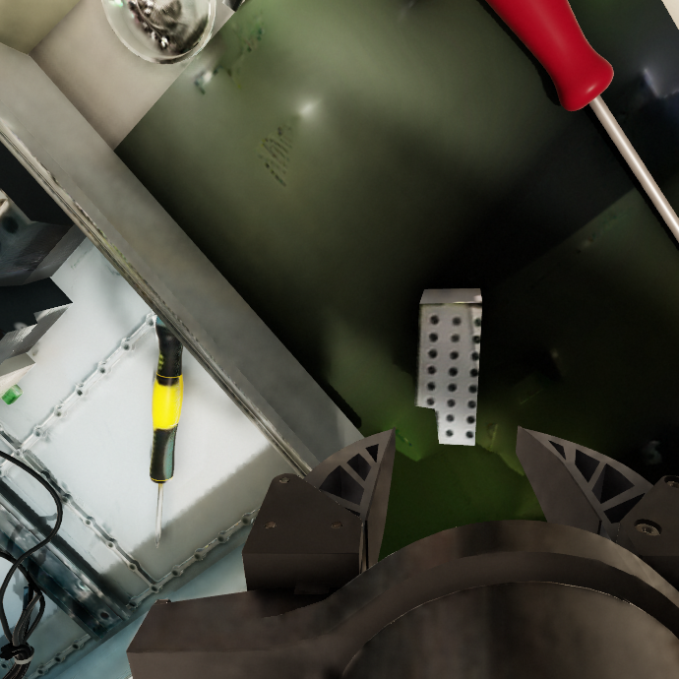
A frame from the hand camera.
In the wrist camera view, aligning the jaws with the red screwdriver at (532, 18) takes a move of 3 centimetres right and 15 centimetres up.
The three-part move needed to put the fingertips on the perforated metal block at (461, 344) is 1 centimetre right, 1 centimetre up and 6 centimetres forward.
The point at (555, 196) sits 13 centimetres from the gripper's fingertips.
